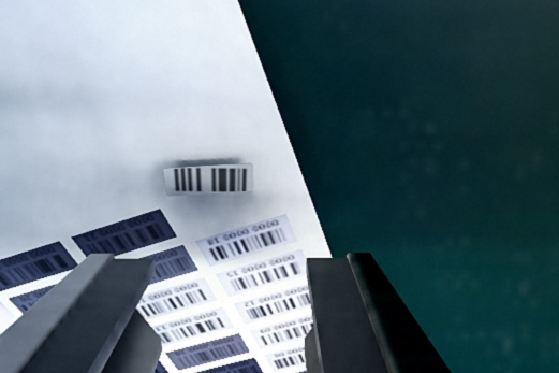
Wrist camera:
Question: How far ahead of the fingertips, along the gripper's axis, is the small barcode label sticker @ 180,182?
Answer: Around 16 mm.

Question: How far ahead of the fingertips, along the gripper's axis, is the spot at pixel 504,81?
Answer: Around 16 mm.

Question: How far ahead of the fingertips, along the gripper's axis, is the spot at pixel 384,239?
Answer: Around 29 mm.

Question: Within 9.7 mm, is the end effector aimed at the small barcode label sticker @ 180,182? (Y/N)
Answer: N.

Question: Looking through the gripper camera, what's the vertical distance between the gripper's aim line and the spot at pixel 504,81?
Answer: Up 39 mm.

